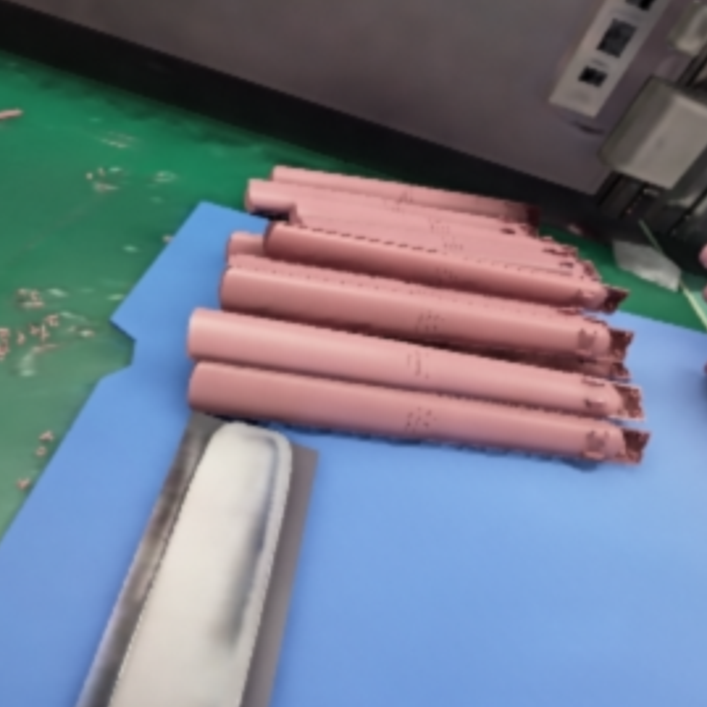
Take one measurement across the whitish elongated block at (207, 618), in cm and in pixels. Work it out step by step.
Real span ≈ 6.8 cm
Edges: (119, 594), (281, 639)
Span in pixels = sqrt((281 - 119)^2 + (639 - 594)^2) = 168 px
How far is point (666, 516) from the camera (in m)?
0.321
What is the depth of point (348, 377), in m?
0.286
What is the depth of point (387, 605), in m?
0.237
